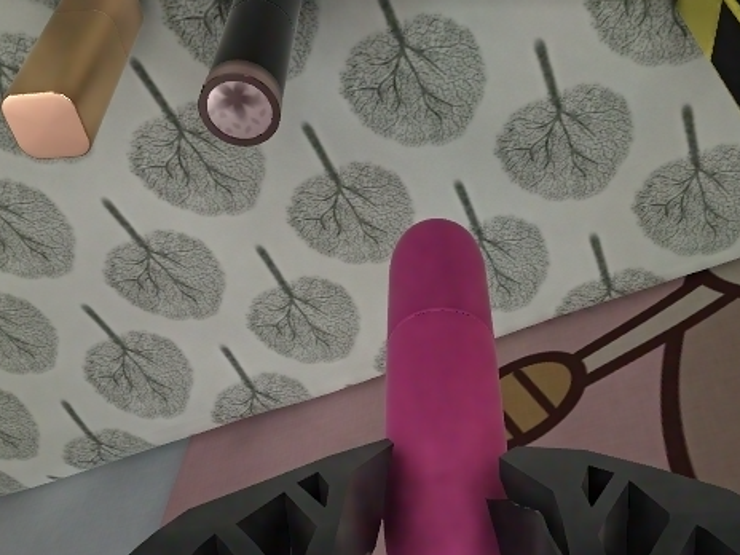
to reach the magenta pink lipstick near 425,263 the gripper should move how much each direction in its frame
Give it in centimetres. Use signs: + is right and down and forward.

-0.3, -2.7, +3.4

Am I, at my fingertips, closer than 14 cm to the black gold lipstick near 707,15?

no

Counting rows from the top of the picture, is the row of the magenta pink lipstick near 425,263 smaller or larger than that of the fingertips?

smaller

